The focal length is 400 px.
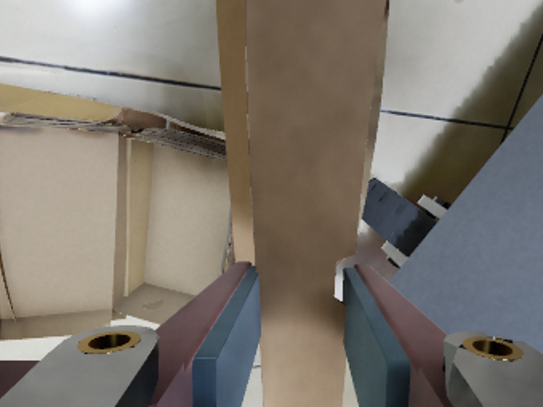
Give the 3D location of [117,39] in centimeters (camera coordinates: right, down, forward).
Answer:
(-13.6, -14.5, 39.8)

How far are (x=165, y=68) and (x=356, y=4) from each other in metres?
0.374

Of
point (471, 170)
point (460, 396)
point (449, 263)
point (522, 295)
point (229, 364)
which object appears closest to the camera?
point (460, 396)

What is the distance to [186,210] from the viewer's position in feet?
1.357

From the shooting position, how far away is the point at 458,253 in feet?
0.940

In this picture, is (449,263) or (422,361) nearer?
(422,361)

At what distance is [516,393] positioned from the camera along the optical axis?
0.030 m

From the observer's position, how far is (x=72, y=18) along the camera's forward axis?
384 millimetres

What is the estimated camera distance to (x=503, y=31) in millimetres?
492

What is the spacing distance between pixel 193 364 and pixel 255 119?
5.1 centimetres

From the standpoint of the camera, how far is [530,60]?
20.40 inches

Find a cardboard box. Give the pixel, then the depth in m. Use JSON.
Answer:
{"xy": [64, 295], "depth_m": 0.389}

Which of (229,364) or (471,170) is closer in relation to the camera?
(229,364)

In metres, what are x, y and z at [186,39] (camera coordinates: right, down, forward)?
(-0.078, -0.153, 0.411)

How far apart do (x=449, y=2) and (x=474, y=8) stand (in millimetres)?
38

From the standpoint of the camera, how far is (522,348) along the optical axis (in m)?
0.039

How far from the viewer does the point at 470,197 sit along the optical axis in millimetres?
303

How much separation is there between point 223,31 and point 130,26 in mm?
239
